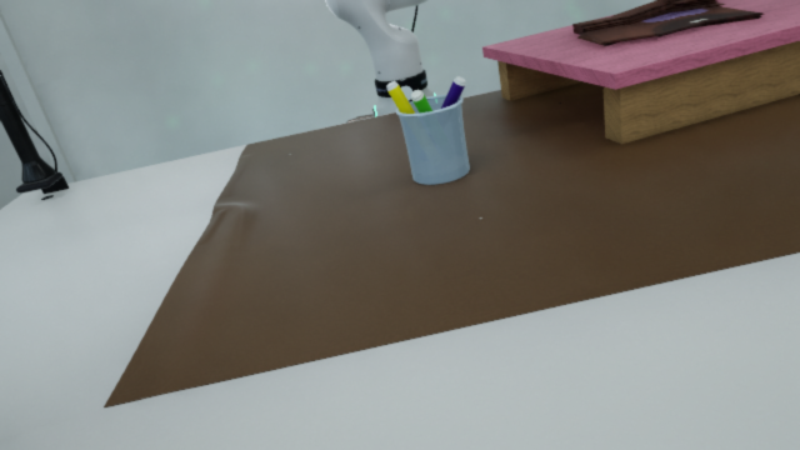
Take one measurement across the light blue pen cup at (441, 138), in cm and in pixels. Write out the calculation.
Actual span ≈ 8.0 cm
Endpoints: (406, 144), (464, 135)
Apparent span = √((464 - 406)² + (144 - 135)²) = 59 px
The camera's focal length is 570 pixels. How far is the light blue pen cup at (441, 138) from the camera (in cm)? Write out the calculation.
Distance from the camera = focal length · actual span / apparent span = 570 · 8.0 / 59 = 77.3 cm
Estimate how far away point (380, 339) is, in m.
0.473
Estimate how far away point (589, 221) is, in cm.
58.9
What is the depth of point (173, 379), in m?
0.478
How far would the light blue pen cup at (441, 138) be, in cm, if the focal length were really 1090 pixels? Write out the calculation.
Distance from the camera = focal length · actual span / apparent span = 1090 · 8.0 / 59 = 147.8 cm
